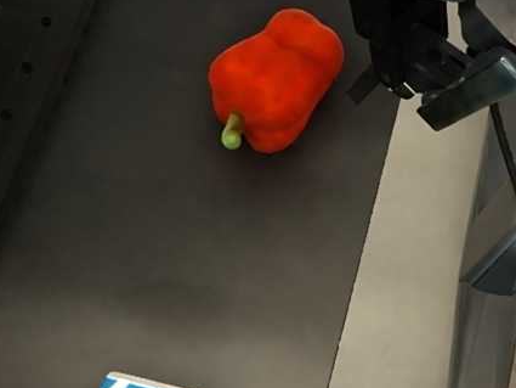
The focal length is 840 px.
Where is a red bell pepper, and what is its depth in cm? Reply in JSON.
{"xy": [254, 83], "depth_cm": 36.5}
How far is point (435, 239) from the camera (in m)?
1.145
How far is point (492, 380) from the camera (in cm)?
105.2
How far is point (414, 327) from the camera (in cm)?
110.1
